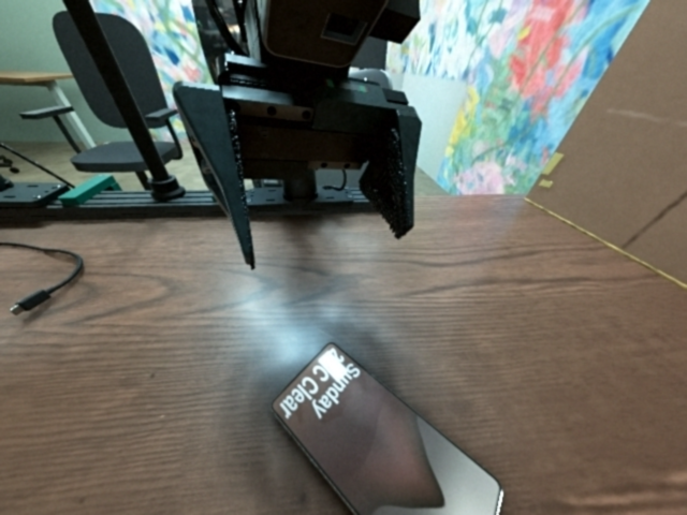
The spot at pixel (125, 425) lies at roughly 178 mm from the camera.
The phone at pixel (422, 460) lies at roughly 163 mm from the camera.
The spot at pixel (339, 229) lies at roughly 400 mm from the camera.
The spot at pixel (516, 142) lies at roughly 1535 mm from the camera.
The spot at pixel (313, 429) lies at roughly 174 mm from the camera.
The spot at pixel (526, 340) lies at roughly 250 mm from the camera.
